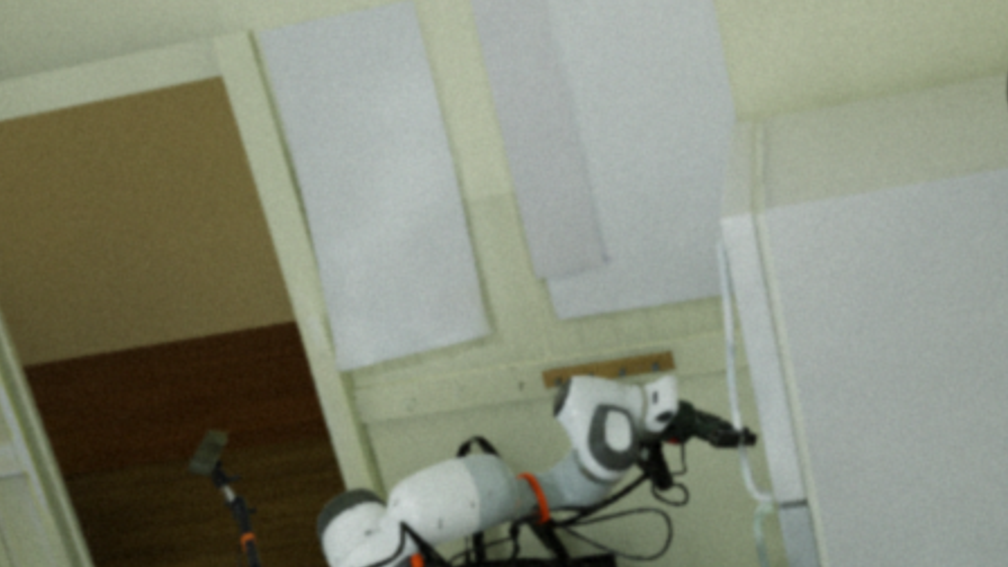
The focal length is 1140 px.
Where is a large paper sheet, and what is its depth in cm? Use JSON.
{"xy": [388, 205], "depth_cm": 267.5}
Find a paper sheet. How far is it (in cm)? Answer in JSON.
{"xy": [635, 147], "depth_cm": 259.4}
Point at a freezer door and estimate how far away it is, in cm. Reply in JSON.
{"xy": [779, 433], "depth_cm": 191.4}
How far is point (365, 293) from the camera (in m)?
2.704
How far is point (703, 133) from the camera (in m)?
2.570
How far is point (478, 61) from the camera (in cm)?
258.5
